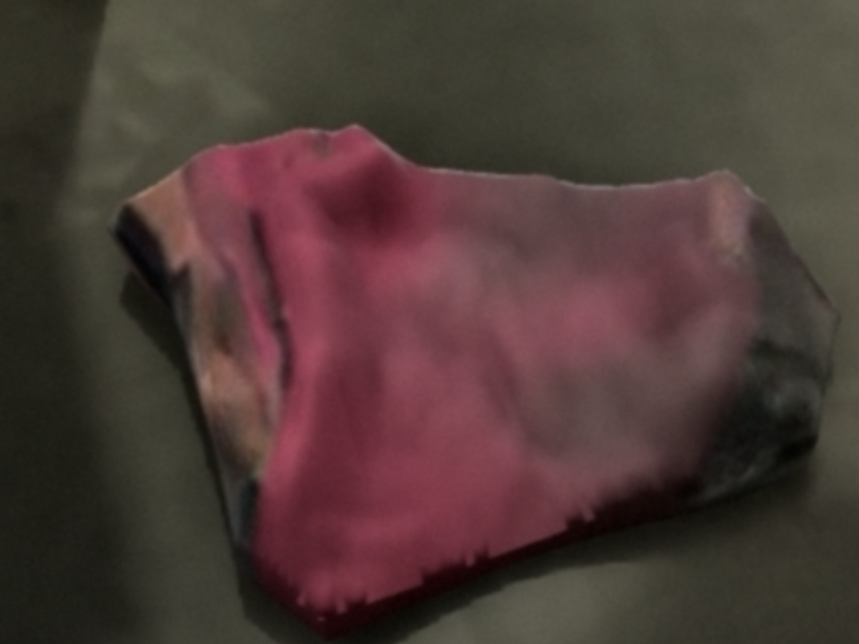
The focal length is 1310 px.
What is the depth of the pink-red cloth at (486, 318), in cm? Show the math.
Physical span ≈ 17.5 cm
Endpoints: (205, 417), (776, 218)
Apparent span = √((776 − 205)² + (417 − 218)²) = 605 px
Depth = focal length × physical span / apparent span = 1310 × 17.5 / 605 = 37.9 cm
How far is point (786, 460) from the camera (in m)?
0.382
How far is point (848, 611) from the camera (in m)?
0.379
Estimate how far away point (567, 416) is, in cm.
39.1
